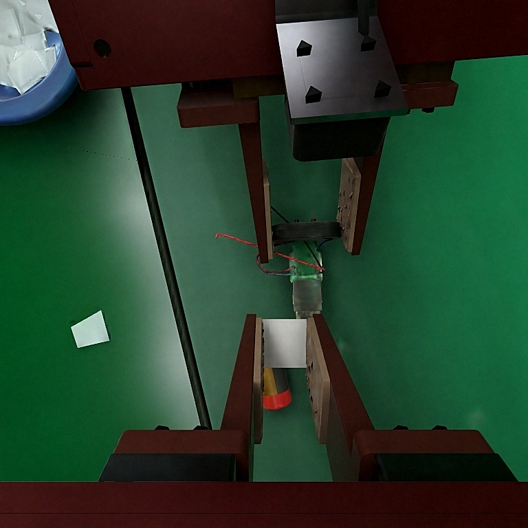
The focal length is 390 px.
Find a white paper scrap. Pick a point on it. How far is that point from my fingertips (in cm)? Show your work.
Where the fingertips would meet: at (284, 343), depth ≈ 14.5 cm
White paper scrap: at (86, 331), depth ≈ 21.3 cm
Forward = object depth − fingertip depth = 21.3 − 14.5 = 6.8 cm
Right of the fingertips ≈ -10.6 cm
Down from the fingertips ≈ 0.7 cm
Distance = √(forward² + right² + down²) = √(6.8² + (-10.6)² + 0.7²) = 12.6 cm
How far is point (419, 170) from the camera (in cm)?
21.8
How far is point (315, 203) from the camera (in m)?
0.218
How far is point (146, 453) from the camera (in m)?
0.072
